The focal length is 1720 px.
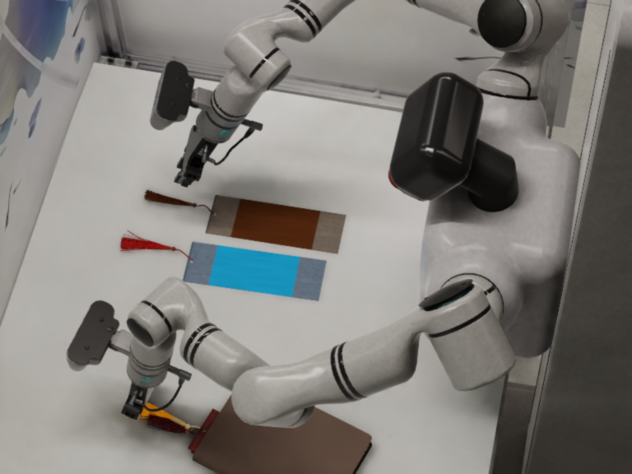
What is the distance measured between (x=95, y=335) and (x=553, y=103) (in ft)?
2.801

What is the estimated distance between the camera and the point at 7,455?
245.3 centimetres

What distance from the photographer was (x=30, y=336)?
255.1 cm

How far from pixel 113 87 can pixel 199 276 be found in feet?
1.266

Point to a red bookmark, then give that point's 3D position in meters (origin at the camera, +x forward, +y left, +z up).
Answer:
(174, 426), at (2.464, 0.203, -0.272)

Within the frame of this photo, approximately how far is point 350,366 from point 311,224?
65.0 centimetres

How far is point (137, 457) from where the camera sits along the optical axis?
244.7cm

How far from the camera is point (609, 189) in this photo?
6.235 ft

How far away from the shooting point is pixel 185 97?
7.787 ft

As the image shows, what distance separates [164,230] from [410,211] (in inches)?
14.98

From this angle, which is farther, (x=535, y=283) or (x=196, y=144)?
(x=196, y=144)

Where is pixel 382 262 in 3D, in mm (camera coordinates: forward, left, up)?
(2603, -100, -39)

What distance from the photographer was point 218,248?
262.1cm

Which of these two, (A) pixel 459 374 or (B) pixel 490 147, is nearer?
(A) pixel 459 374

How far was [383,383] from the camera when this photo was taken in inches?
79.23

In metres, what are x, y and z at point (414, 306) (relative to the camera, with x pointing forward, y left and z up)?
(2.563, -0.147, -0.104)

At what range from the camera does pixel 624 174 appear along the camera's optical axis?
6.133 ft

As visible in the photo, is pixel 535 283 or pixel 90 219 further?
pixel 90 219
